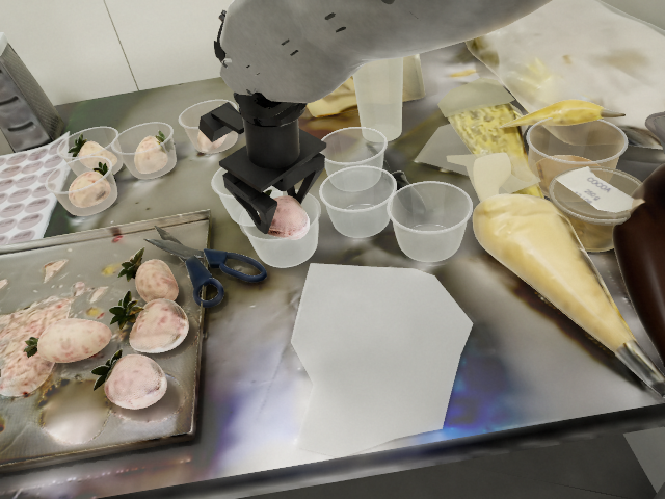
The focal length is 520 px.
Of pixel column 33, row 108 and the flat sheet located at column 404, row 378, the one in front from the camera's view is the flat sheet located at column 404, row 378.
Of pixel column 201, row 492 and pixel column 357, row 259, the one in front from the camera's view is pixel column 201, row 492.
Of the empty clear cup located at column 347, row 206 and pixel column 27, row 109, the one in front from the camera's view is the empty clear cup located at column 347, row 206.
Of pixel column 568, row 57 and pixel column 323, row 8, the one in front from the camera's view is pixel column 323, row 8.
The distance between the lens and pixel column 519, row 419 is 18.3 inches.
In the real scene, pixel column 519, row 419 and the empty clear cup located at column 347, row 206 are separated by 14.3 inches, point to point.
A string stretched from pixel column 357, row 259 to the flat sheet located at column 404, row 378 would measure 7.3 inches.
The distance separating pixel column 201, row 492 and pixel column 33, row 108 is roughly 30.6 inches.
